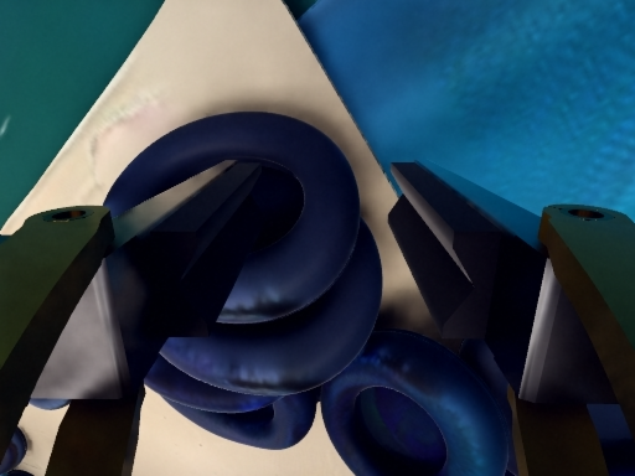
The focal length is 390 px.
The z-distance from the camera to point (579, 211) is 5.4 cm.
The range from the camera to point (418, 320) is 18.8 cm.
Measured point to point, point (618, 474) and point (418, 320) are 9.2 cm apart.
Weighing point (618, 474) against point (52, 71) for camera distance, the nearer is point (618, 474).
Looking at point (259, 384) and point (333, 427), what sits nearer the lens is point (259, 384).
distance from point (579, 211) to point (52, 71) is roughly 24.3 cm
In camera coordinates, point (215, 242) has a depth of 8.9 cm.
